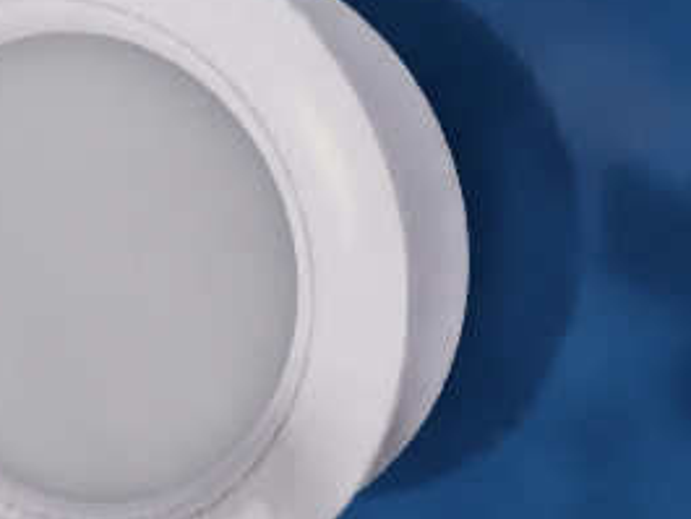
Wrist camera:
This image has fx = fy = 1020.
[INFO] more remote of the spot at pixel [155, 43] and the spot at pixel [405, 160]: the spot at pixel [405, 160]
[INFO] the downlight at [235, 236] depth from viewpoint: 17.2 cm
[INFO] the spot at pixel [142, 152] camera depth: 17.5 cm
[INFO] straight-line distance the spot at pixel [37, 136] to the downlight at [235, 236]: 4.0 cm
